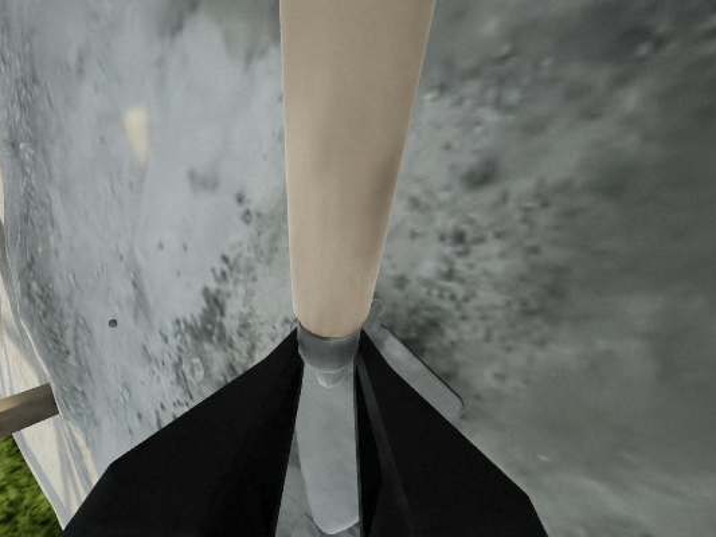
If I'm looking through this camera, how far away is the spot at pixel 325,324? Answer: 7.6 cm
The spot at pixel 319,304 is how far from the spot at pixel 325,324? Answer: 0.7 cm
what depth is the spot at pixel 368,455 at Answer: 8.5 cm
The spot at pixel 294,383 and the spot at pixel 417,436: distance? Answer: 5.8 cm
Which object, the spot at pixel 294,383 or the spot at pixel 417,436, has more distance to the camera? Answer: The spot at pixel 294,383
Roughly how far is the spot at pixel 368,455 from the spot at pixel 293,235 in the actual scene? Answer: 7.4 cm
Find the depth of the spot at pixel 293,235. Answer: 6.7 cm
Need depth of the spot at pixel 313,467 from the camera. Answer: 19.9 cm
